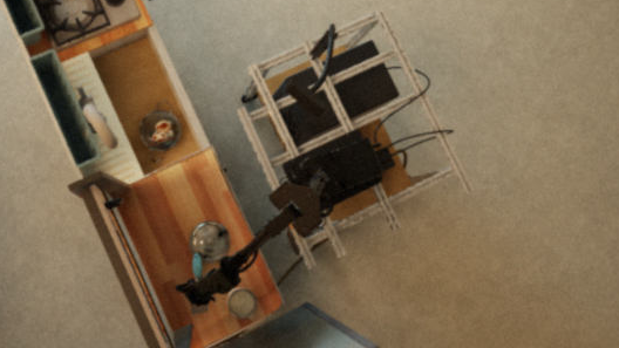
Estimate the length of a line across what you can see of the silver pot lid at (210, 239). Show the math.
Actual span ~ 9.0 cm
Edge pixels: (210, 221), (210, 262)
Apparent span = 262 - 221 = 41 px
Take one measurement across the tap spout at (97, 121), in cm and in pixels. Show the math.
Actual span ~ 10.4 cm
Edge pixels: (85, 105), (115, 147)
Apparent span = sqrt((115 - 85)**2 + (147 - 105)**2) = 52 px
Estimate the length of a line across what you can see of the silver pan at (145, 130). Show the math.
Actual span ~ 9.7 cm
Edge pixels: (144, 143), (179, 120)
Apparent span = sqrt((179 - 144)**2 + (143 - 120)**2) = 42 px
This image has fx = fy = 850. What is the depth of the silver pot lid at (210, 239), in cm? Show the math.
Depth = focal length * actual span / apparent span = 850 * 9.0 / 41 = 186.6 cm
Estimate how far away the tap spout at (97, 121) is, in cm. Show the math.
Depth = focal length * actual span / apparent span = 850 * 10.4 / 52 = 170.0 cm
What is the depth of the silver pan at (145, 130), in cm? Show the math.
Depth = focal length * actual span / apparent span = 850 * 9.7 / 42 = 196.3 cm
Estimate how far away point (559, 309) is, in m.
2.496
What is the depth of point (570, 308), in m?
2.501
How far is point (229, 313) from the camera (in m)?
1.864
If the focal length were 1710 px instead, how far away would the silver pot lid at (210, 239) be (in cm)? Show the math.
Depth = focal length * actual span / apparent span = 1710 * 9.0 / 41 = 375.4 cm
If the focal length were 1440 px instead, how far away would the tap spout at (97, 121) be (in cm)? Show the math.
Depth = focal length * actual span / apparent span = 1440 * 10.4 / 52 = 288.0 cm
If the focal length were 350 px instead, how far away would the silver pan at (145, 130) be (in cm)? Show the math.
Depth = focal length * actual span / apparent span = 350 * 9.7 / 42 = 80.8 cm
